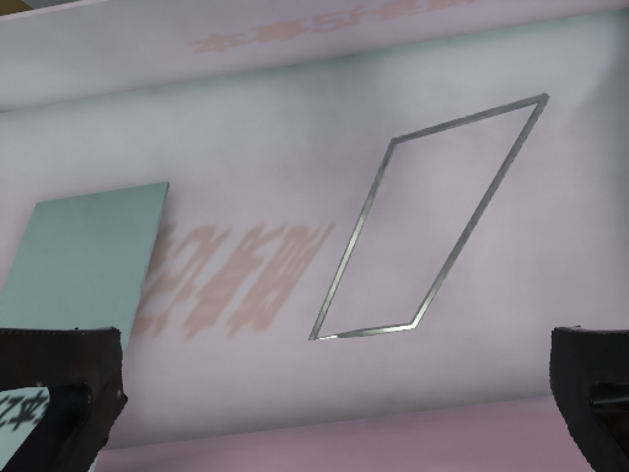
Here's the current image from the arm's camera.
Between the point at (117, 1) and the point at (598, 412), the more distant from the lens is the point at (117, 1).
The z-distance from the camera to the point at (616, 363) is 3in.
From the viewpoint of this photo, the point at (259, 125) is 8in away.
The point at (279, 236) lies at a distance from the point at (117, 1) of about 4in.
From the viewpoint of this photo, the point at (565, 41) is 7in away.
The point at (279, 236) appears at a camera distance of 8in.
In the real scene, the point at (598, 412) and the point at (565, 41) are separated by 7in, point to point.
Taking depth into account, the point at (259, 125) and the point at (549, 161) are 5in apart.
